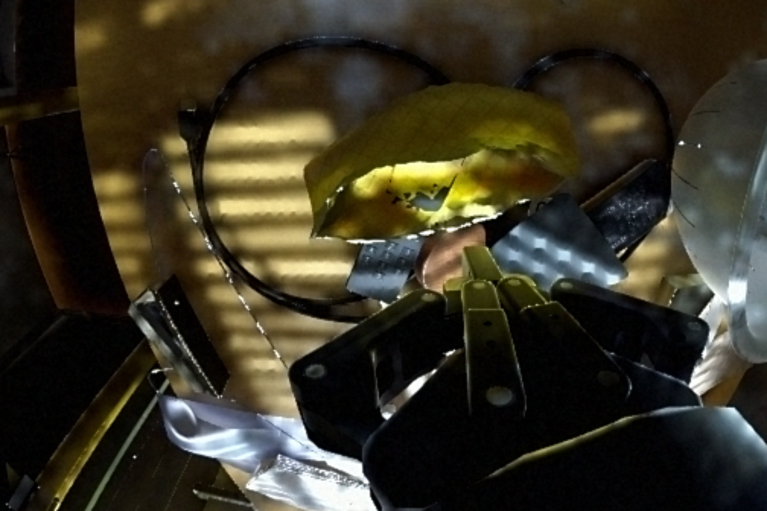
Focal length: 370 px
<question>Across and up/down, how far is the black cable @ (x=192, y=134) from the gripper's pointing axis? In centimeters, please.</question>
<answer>left: 20.7 centimeters and up: 5.9 centimeters</answer>
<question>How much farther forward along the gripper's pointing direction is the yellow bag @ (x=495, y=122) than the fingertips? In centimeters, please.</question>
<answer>8.9 centimeters</answer>
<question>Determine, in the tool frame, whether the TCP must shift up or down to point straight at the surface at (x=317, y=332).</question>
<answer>down</answer>
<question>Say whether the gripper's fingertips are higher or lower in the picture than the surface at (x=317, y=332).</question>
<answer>higher</answer>
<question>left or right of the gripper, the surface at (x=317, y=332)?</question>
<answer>left</answer>
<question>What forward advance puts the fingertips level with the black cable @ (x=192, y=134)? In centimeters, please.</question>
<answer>11.8 centimeters</answer>
